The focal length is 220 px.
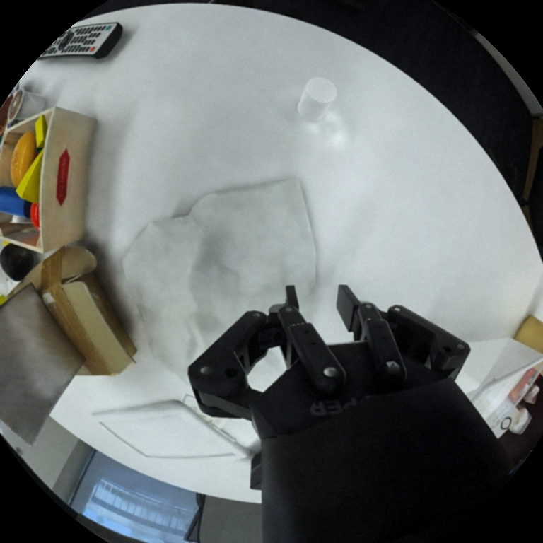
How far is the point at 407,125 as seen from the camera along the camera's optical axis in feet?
0.475

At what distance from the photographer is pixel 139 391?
25.4 cm

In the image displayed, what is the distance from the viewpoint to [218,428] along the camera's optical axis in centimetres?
27.5

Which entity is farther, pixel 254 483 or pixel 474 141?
pixel 254 483

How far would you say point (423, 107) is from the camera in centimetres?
13.6

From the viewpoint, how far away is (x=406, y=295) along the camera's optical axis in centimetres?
20.3

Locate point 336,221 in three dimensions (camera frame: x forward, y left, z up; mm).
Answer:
(178, -56, 43)

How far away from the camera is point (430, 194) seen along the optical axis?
167 millimetres

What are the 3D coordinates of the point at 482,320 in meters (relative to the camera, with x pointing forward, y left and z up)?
(0.224, -0.334, -0.078)

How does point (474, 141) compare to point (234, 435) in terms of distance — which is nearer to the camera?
point (474, 141)

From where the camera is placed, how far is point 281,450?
0.042 meters

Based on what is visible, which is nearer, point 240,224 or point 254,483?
point 240,224

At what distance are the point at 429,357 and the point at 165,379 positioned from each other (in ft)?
0.943

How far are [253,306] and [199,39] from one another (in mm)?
272

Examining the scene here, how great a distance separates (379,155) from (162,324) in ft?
0.884

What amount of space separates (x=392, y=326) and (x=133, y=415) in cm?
40.6

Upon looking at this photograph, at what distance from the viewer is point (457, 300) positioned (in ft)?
0.684
